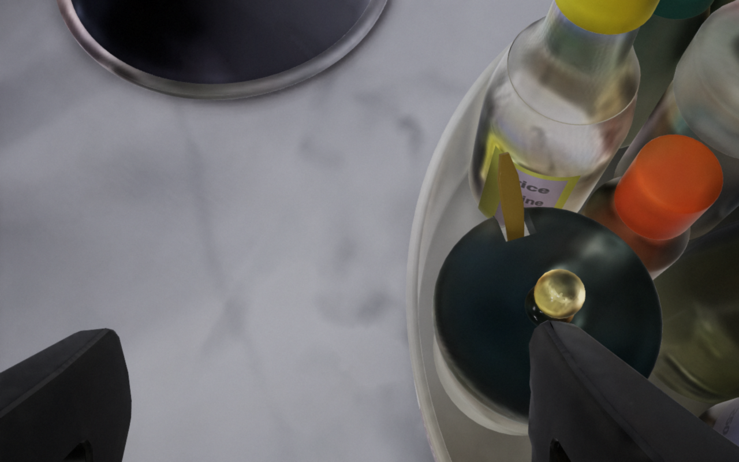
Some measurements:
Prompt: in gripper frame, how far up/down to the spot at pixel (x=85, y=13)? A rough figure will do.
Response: 0.04 meters down

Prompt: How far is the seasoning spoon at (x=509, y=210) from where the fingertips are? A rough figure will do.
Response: 0.16 meters

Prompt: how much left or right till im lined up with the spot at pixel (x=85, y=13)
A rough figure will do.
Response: 0.15 meters left

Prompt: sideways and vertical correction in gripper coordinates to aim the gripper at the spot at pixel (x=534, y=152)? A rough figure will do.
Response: 0.06 meters right, 0.05 meters down

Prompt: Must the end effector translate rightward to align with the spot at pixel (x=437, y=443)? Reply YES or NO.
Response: YES

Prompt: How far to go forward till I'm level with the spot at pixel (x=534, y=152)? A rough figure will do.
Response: 0.16 meters

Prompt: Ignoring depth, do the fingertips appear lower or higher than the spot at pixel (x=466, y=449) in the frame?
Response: higher

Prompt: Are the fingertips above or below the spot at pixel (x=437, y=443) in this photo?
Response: above

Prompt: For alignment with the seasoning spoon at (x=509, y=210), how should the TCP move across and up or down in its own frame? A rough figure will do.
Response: 0.05 meters right, 0.06 meters down

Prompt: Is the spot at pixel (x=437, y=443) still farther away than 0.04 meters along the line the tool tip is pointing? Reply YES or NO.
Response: YES

